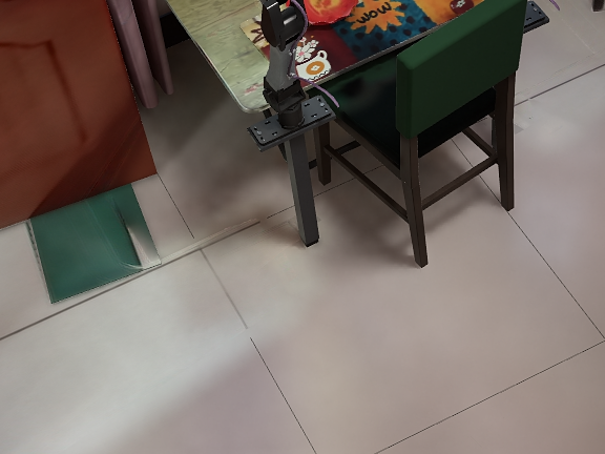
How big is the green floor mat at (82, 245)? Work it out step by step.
True size ≈ 31.7 cm
Edges: (41, 261), (145, 223)
Apparent size = √((145 - 41)² + (261 - 223)²) = 111 px
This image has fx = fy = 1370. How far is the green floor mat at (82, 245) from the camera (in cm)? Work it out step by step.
Depth = focal length · true size / apparent size = 1370 · 31.7 / 111 = 391.3 cm
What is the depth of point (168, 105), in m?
4.188
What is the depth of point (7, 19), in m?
3.401
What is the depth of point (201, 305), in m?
3.736
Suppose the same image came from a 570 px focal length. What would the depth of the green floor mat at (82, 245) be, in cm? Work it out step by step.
Depth = focal length · true size / apparent size = 570 · 31.7 / 111 = 162.8 cm
